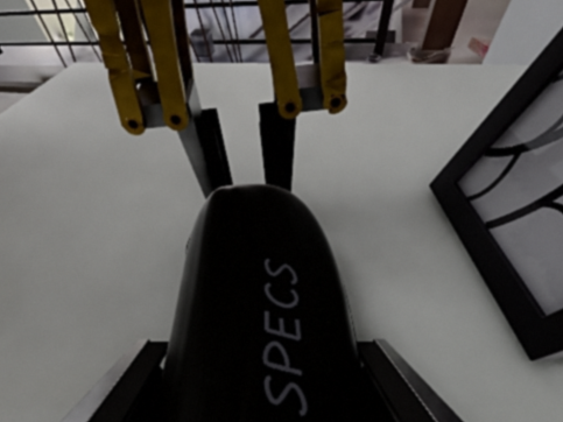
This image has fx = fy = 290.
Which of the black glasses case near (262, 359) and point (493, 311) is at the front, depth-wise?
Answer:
The closer one is the black glasses case near (262, 359).
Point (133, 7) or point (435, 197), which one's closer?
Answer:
Point (133, 7) is nearer.
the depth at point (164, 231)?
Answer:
Maybe 19.1 cm.
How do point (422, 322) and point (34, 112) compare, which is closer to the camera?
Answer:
I'd say point (422, 322).
